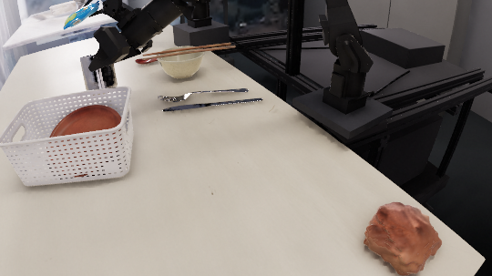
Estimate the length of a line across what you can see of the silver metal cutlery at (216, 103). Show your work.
Real size ≈ 20.8 cm
Endpoints: (163, 109), (262, 99)
Size in pixels = sqrt((262 - 163)^2 + (109 - 99)^2) = 100 px
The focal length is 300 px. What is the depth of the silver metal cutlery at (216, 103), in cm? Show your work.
Depth = focal length * real size / size in pixels = 300 * 20.8 / 100 = 62.4 cm
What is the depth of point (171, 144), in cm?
51.2
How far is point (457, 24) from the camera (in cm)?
140.6
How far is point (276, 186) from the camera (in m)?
0.419
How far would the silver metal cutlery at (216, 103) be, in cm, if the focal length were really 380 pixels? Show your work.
Depth = focal length * real size / size in pixels = 380 * 20.8 / 100 = 79.0 cm
